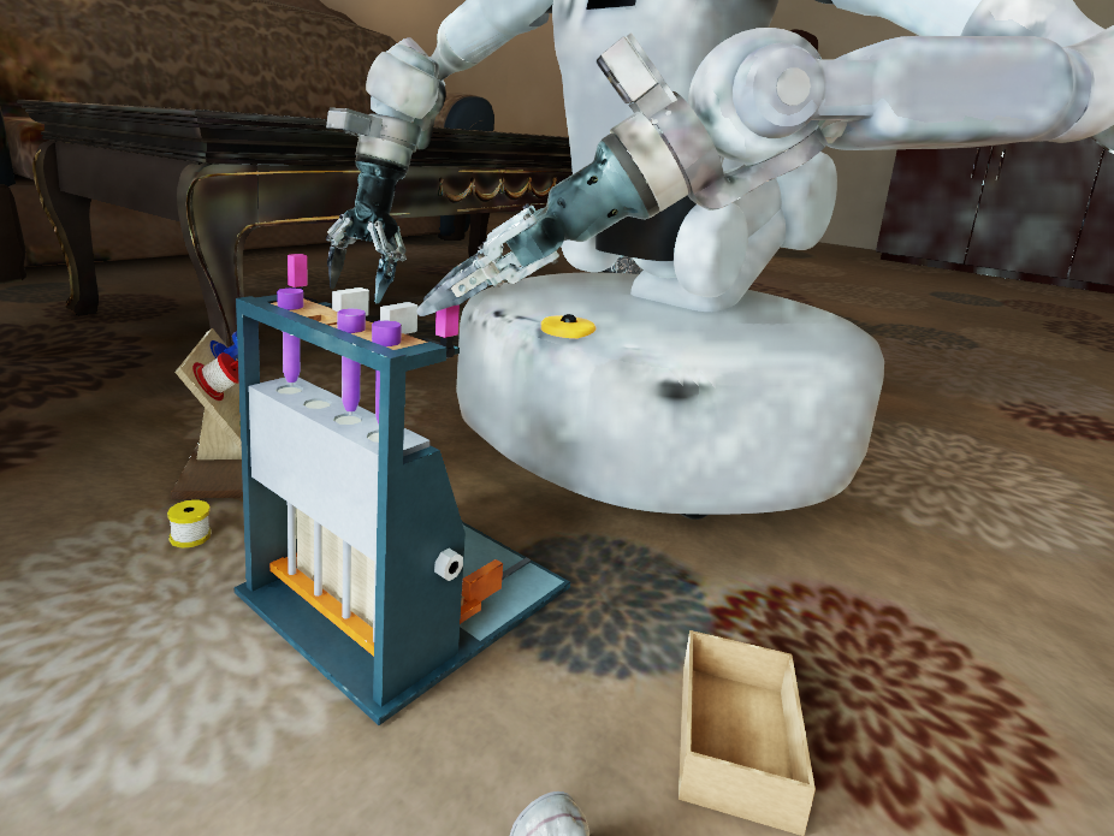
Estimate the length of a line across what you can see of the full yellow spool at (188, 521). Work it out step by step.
Physical span ≈ 5.7 cm
Opposite edges: (188, 500), (190, 547)
Span in pixels = sqrt((190 - 188)^2 + (547 - 500)^2) = 47 px
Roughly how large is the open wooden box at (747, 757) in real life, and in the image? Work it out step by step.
Physical span ≈ 15.6 cm
Opposite edges: (745, 819), (752, 645)
Span in pixels = sqrt((752 - 745)^2 + (819 - 645)^2) = 174 px
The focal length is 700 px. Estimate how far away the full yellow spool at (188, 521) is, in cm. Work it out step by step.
Distance from the camera = focal length * physical span / span in pixels = 700 * 5.7 / 47 = 84.9 cm
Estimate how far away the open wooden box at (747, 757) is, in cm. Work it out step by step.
Distance from the camera = focal length * physical span / span in pixels = 700 * 15.6 / 174 = 62.8 cm
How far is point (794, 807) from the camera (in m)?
0.53
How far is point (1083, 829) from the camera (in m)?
0.56
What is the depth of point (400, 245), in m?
0.94
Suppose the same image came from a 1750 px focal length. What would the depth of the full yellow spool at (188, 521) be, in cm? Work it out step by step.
Distance from the camera = focal length * physical span / span in pixels = 1750 * 5.7 / 47 = 212.2 cm
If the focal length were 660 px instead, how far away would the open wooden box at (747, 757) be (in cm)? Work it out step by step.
Distance from the camera = focal length * physical span / span in pixels = 660 * 15.6 / 174 = 59.2 cm
